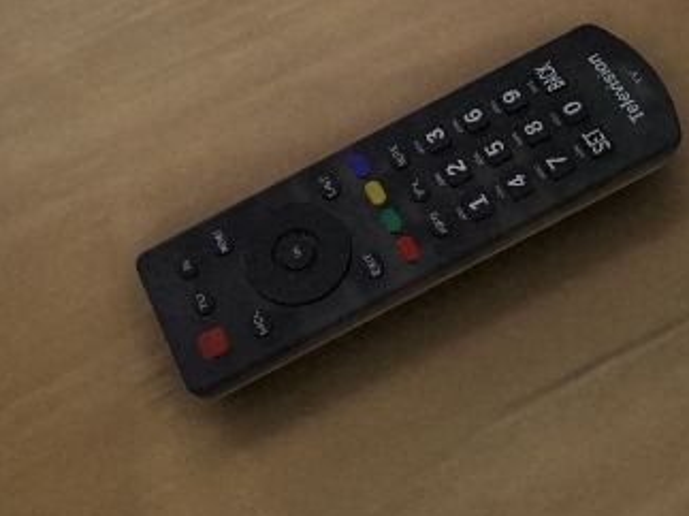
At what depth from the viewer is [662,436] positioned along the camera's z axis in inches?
10.48

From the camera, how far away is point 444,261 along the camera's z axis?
0.880 feet

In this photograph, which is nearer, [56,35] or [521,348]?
[521,348]

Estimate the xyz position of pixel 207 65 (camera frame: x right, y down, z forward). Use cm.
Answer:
(-4.7, -6.7, 33.4)

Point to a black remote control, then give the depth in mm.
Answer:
(233, 301), 274 mm

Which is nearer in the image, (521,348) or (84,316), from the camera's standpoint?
(521,348)

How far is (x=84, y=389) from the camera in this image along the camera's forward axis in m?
0.297

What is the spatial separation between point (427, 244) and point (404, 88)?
7.1cm

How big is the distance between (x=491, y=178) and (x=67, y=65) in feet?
0.535

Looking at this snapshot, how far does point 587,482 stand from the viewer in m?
0.265

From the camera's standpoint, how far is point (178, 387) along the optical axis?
0.959 feet

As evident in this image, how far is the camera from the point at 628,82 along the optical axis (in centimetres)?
28.0

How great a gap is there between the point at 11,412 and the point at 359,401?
0.107 m

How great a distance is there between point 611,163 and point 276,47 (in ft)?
0.407

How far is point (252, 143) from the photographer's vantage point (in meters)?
0.320

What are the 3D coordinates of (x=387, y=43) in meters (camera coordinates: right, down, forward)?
(0.014, -0.072, 0.326)

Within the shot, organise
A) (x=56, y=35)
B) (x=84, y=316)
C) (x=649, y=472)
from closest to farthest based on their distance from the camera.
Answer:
(x=649, y=472) → (x=84, y=316) → (x=56, y=35)

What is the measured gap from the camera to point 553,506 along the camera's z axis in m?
0.264
